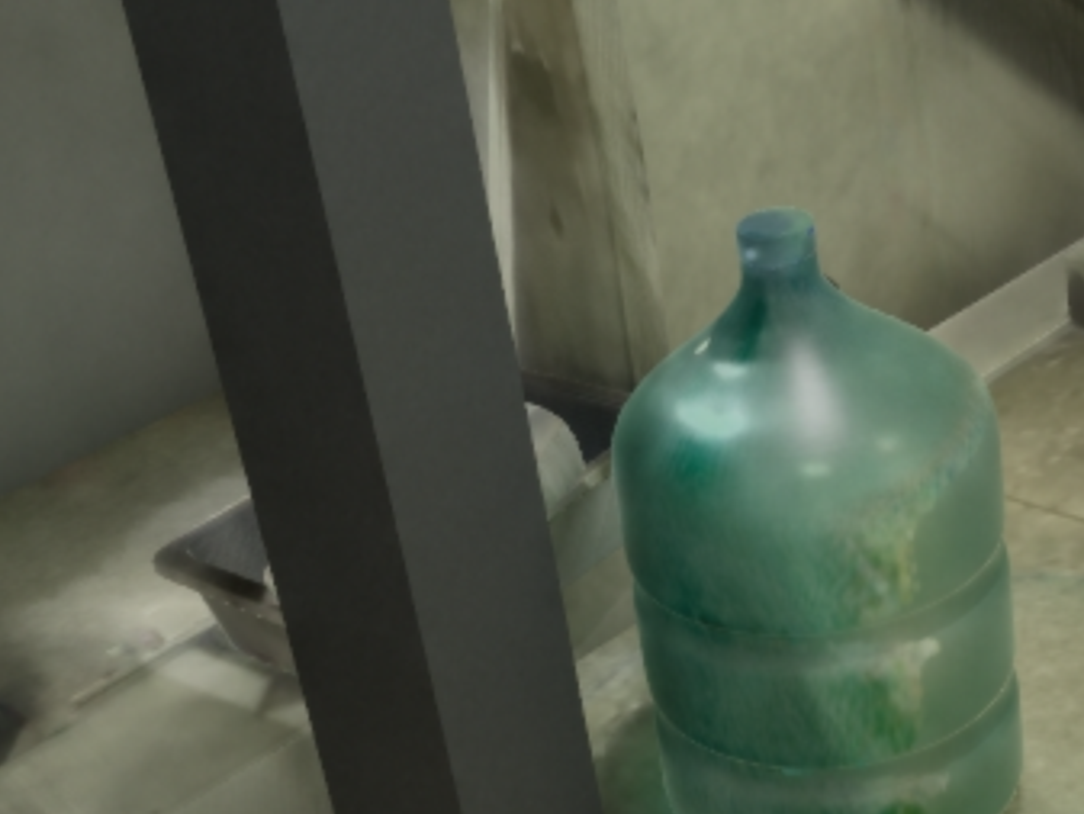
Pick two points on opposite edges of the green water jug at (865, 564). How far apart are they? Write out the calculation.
True size ~ 26.2 cm
Opposite edges: (634, 595), (1006, 546)
Size in the image = sqrt((1006 - 634)**2 + (595 - 546)**2) = 375 px
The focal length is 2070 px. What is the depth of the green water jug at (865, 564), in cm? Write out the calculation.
Depth = focal length * true size / size in the image = 2070 * 26.2 / 375 = 144.6 cm
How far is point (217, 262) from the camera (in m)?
1.327
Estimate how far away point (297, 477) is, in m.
1.378
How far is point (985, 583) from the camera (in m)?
1.430
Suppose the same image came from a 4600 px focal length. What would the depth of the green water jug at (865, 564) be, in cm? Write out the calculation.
Depth = focal length * true size / size in the image = 4600 * 26.2 / 375 = 321.4 cm
